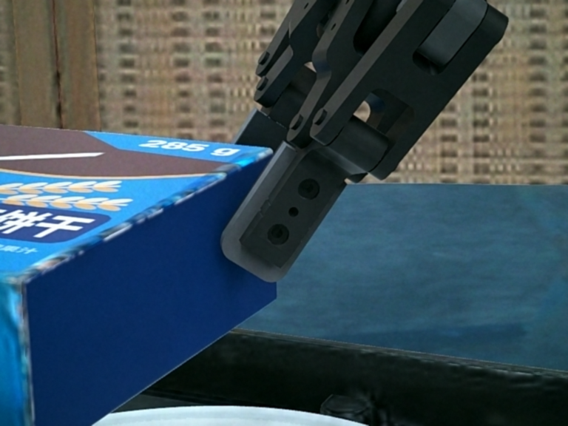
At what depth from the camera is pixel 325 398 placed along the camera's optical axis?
0.709 m

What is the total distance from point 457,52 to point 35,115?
2.977 feet

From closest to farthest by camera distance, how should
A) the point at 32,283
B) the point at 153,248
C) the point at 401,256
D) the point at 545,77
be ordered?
the point at 32,283, the point at 153,248, the point at 401,256, the point at 545,77

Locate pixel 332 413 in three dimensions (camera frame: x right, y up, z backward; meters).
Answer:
(0.018, -0.074, -0.692)

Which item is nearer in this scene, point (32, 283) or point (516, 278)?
point (32, 283)

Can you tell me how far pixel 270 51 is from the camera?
2.019 ft

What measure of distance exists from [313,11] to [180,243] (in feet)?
0.314

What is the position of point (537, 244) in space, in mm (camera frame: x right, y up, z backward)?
(123, -15, -907)

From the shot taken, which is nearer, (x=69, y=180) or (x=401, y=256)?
(x=69, y=180)

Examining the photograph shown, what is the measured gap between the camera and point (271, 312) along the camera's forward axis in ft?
2.731

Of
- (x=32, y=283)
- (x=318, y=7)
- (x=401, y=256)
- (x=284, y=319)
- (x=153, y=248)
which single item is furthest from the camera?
(x=401, y=256)

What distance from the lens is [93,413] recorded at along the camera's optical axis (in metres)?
0.494

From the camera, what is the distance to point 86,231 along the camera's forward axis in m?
0.495

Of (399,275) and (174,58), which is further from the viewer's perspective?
(174,58)

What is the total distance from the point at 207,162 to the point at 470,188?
0.452 meters

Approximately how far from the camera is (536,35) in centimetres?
131.4

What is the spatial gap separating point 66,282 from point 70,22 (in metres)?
0.905

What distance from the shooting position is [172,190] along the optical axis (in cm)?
53.3

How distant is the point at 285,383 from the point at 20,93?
0.710 m

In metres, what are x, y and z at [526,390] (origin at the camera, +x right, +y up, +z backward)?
(0.088, -0.064, -0.674)

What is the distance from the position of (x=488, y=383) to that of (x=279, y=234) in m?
0.163

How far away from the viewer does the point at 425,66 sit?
0.514 meters

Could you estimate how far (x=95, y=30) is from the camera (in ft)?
4.469
